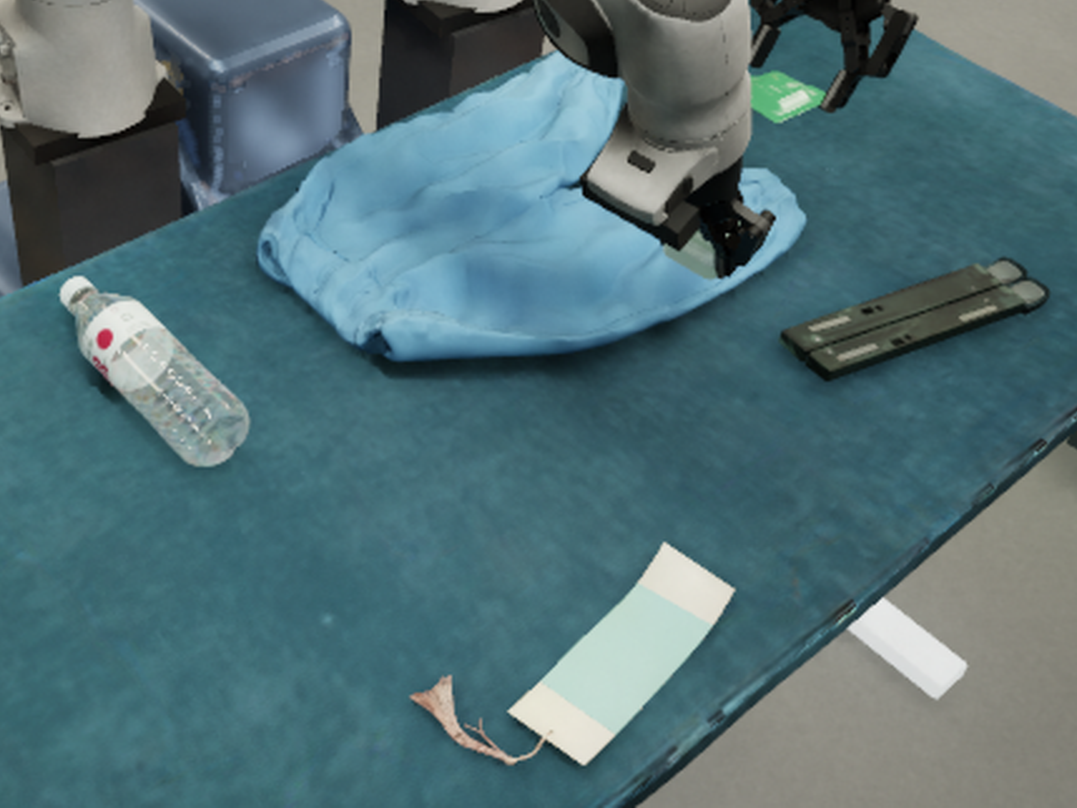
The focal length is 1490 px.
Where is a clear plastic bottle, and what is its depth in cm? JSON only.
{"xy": [197, 430], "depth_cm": 116.2}
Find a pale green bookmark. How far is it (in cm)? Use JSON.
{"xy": [621, 638], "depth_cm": 111.3}
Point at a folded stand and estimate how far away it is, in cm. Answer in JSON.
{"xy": [877, 340], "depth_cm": 135.4}
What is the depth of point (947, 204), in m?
1.539
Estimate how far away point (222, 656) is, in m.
1.078
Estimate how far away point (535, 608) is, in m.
1.129
